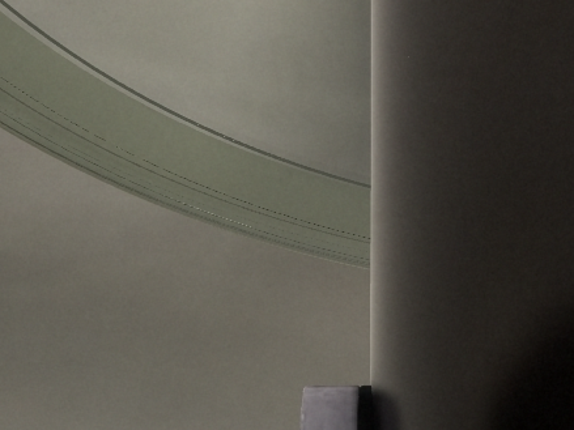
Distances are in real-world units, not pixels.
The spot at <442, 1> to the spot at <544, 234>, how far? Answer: about 2.9 centimeters
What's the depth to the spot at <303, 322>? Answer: about 33.3 centimeters
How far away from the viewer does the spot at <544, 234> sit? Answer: about 10.9 centimeters
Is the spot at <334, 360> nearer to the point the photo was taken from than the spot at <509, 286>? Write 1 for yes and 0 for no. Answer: 0
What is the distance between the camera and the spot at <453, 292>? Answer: about 11.6 centimeters
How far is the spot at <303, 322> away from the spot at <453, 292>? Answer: about 21.8 centimeters
